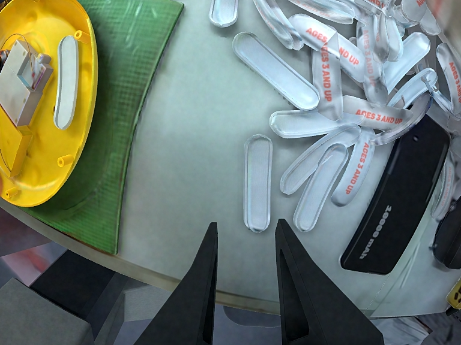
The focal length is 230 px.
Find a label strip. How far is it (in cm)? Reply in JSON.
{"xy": [296, 35], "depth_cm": 12.5}
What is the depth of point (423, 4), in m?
0.093
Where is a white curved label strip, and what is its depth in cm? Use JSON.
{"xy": [68, 87], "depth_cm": 13.4}
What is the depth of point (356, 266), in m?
0.181
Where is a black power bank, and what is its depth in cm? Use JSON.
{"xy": [391, 200], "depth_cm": 16.5}
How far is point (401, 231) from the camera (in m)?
0.174
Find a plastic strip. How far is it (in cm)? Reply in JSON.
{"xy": [258, 161], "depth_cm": 16.3}
